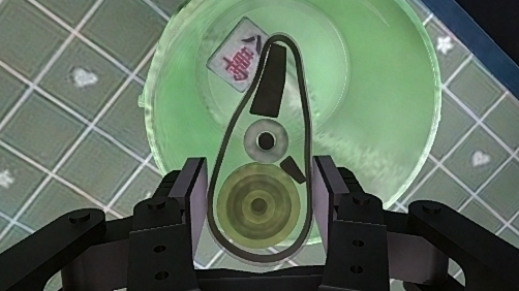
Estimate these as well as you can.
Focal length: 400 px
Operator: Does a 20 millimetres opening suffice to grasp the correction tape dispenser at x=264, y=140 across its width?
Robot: No
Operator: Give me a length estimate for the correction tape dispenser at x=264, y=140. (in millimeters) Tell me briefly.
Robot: About 81 millimetres, I think.
